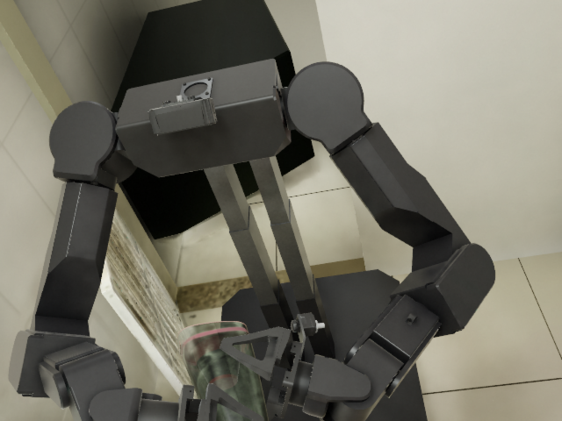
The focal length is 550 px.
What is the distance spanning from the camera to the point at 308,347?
5.555 feet

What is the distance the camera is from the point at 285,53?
2.013 metres

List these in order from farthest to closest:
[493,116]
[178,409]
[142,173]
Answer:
1. [142,173]
2. [493,116]
3. [178,409]

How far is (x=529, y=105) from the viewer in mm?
1575

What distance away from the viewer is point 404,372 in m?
0.735

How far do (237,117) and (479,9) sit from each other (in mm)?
854

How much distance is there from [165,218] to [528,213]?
1.332 meters

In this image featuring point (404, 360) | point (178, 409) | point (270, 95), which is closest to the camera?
point (178, 409)

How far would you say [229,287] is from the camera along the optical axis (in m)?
2.272

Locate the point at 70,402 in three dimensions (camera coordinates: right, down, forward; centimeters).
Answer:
(-24.9, 22.8, 64.9)

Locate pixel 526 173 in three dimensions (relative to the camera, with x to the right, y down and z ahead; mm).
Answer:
(788, -120, 1756)

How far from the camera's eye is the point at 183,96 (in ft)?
2.856

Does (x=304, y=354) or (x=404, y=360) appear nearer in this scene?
(x=404, y=360)

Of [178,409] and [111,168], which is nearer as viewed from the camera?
[178,409]

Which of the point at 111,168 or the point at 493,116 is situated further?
the point at 493,116

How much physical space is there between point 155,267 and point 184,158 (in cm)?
131.7

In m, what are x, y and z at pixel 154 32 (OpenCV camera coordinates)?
(-0.550, -0.777, 2.389)

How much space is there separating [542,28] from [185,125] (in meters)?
1.086

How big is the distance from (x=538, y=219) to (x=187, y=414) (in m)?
1.616

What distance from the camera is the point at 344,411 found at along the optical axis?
2.292 ft

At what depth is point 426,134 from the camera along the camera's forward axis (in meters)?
1.647

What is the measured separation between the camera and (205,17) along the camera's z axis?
2.386 metres

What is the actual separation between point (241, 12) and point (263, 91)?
1648 millimetres
